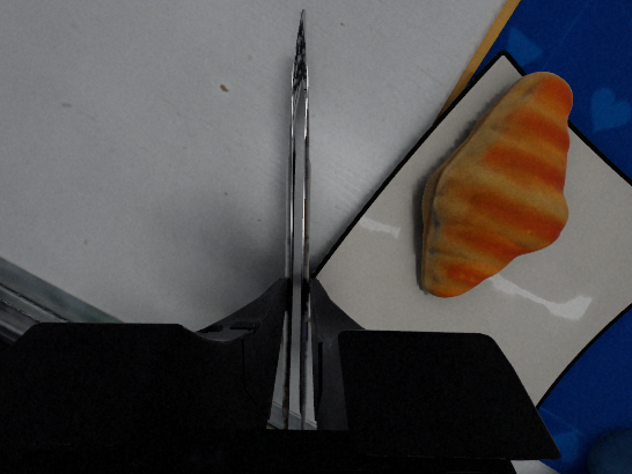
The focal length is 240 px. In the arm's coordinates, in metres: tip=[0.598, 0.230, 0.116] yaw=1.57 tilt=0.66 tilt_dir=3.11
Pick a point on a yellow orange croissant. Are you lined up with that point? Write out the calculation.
Yellow orange croissant: at (527, 163)
Spot straight below the gripper: (297, 259)
Gap right in the image ~ 0.129 m
Gap up in the image ~ 0.070 m
Image right, in the arm's axes = (cos(yaw), sin(yaw)) = (cos(1.57), sin(1.57)) = (0.001, 1.000)
Image up, in the arm's axes = (-sin(yaw), cos(yaw)) = (-1.000, 0.001)
Move = gap right * image right + gap up * image up = 0.129 * (0.001, 1.000) + 0.070 * (-1.000, 0.001) = (-0.070, 0.129) m
Target = tip + move = (0.598, 0.230) + (-0.070, 0.129) = (0.528, 0.359) m
Distance to move = sqrt((-0.070)**2 + 0.129**2) = 0.147 m
Lined up (within 0.02 m)? 0.147 >= 0.02, so no
